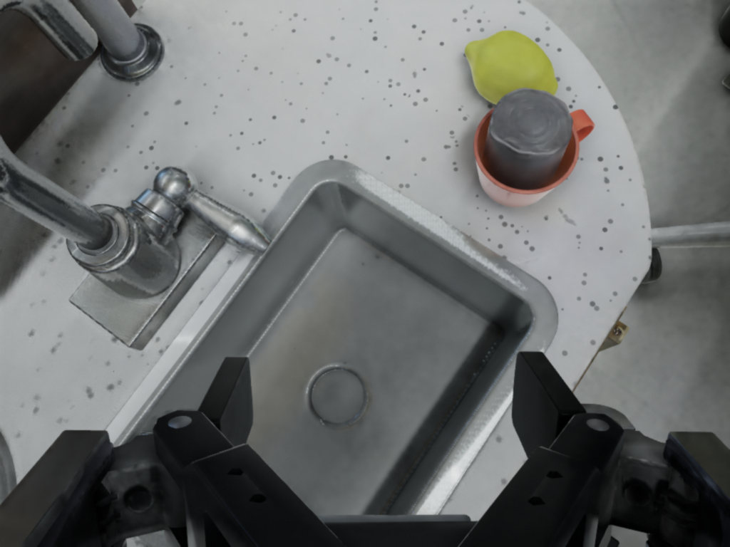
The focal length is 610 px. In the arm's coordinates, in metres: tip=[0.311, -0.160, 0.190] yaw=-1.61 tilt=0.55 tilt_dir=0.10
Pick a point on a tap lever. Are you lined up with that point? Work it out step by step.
Tap lever: pixel (167, 191)
Going straight down, the gripper lands at: (402, 403)
Offset right in the picture ≈ -0.126 m
Offset up in the picture ≈ 0.113 m
Picture right, in the arm's axes = (cos(yaw), sin(yaw)) = (cos(-1.61), sin(-1.61)) = (-0.039, -0.999)
Picture up, in the arm's axes = (-sin(yaw), cos(yaw)) = (0.999, -0.039)
Move = offset right · picture right + offset up · picture up = -0.126 · (-0.039, -0.999) + 0.113 · (0.999, -0.039) = (0.118, 0.121) m
Goal = tip + move = (0.311, -0.160) + (0.118, 0.121) = (0.429, -0.039) m
Distance to move = √(0.118² + 0.121²) = 0.169 m
Lined up (within 0.02 m)? 0.169 ≥ 0.02, so no
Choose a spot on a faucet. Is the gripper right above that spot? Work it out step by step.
Faucet: pixel (94, 233)
Going straight down, the gripper lands at: (402, 403)
Offset right in the picture ≈ -0.144 m
Offset up in the picture ≈ 0.076 m
Picture right, in the arm's axes = (cos(yaw), sin(yaw)) = (cos(-1.61), sin(-1.61)) = (-0.039, -0.999)
Picture up, in the arm's axes = (-sin(yaw), cos(yaw)) = (0.999, -0.039)
Move = offset right · picture right + offset up · picture up = -0.144 · (-0.039, -0.999) + 0.076 · (0.999, -0.039) = (0.082, 0.141) m
Goal = tip + move = (0.311, -0.160) + (0.082, 0.141) = (0.393, -0.019) m
Distance to move = √(0.082² + 0.141²) = 0.163 m
Lined up (within 0.02 m)? 0.163 ≥ 0.02, so no
